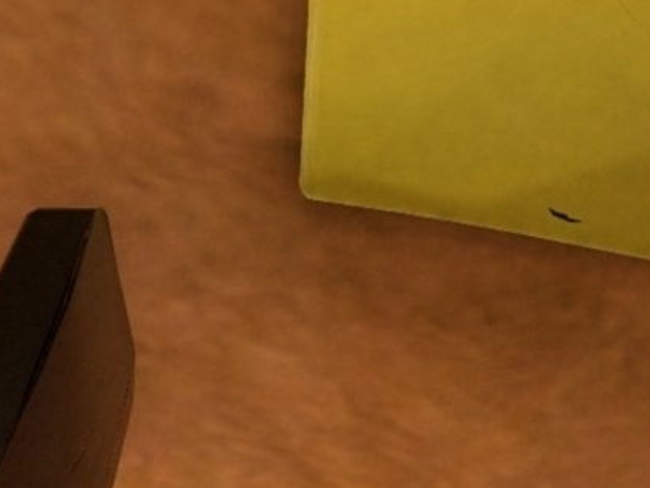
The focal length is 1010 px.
Say whether the surface at <588, 416> is located less than 8.6 cm from the camera that shot this.
A) Yes
B) No
B

Looking from the camera, how much further away is the surface at <447, 279> than the surface at <464, 22>?
A) 4.4 cm
B) 8.3 cm
C) 15.7 cm
D) 2.3 cm
A

What distance is the surface at <166, 485> from the camera at?
A) 16.8 cm
B) 8.6 cm
C) 4.4 cm
D) 32.8 cm
A

